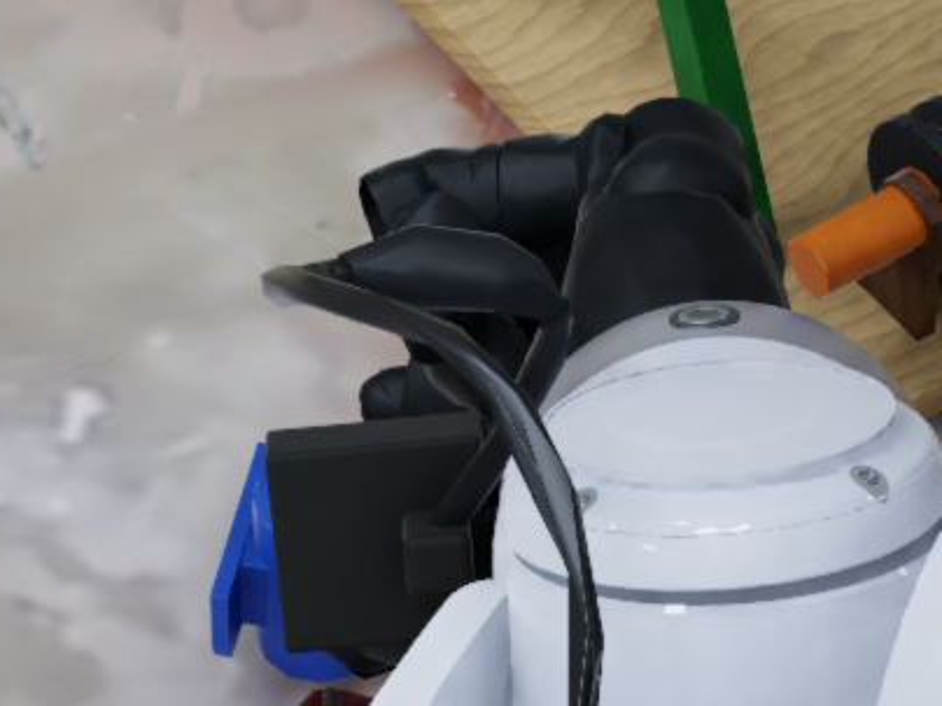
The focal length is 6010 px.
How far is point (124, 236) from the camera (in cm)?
134.2
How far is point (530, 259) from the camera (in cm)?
103.1
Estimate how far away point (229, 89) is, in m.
1.37
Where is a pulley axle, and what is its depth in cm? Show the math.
Position in the image: (887, 210)
Endpoints: (795, 274), (915, 210)
Size in the image = sqrt((915 - 795)**2 + (274 - 210)**2) = 136 px
Real size ~ 2.9 cm
Depth = focal length * real size / size in the image = 6010 * 2.9 / 136 = 128.2 cm
